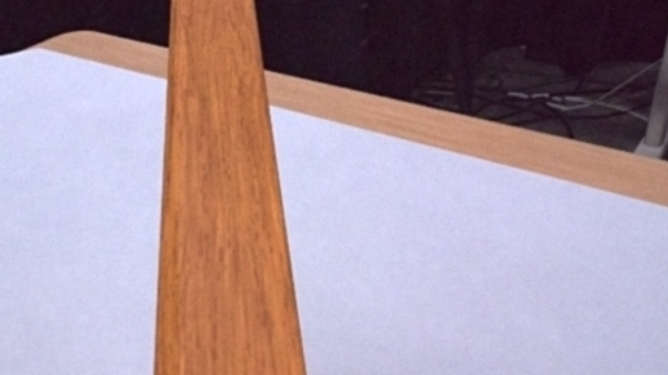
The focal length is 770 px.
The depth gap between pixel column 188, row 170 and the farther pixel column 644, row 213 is 31.7 centimetres.
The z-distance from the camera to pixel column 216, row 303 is 11.3 centimetres.
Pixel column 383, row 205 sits 46.4 centimetres from the camera.
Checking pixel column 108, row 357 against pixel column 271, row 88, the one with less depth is pixel column 108, row 357.
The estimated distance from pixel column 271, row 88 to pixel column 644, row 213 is 32.8 centimetres.
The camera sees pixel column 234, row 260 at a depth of 12.0 centimetres.
